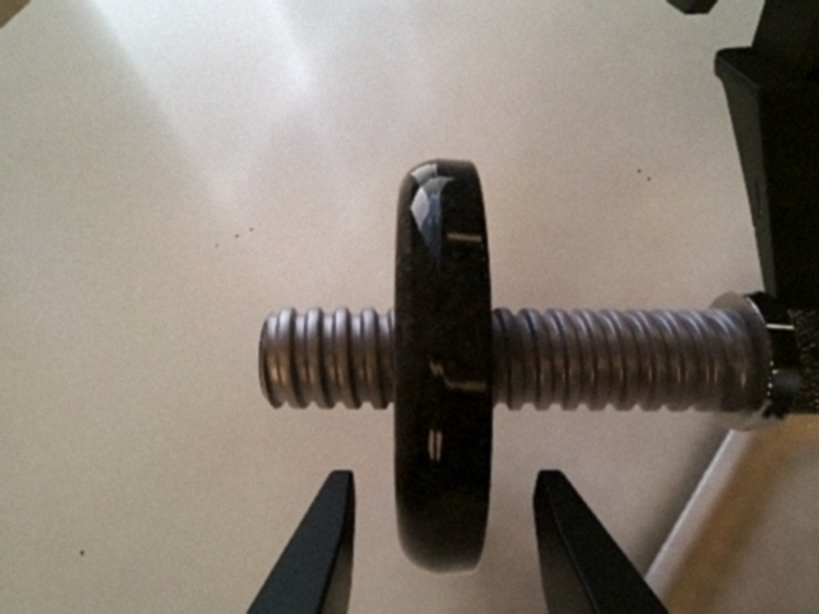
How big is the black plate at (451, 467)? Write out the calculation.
Physical size ≈ 8.0 cm
Opposite edges: (443, 158), (443, 575)
Size in the image = 575 - 158 = 417 px
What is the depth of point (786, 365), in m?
0.126
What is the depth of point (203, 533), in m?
0.201
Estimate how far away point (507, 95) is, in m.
0.285
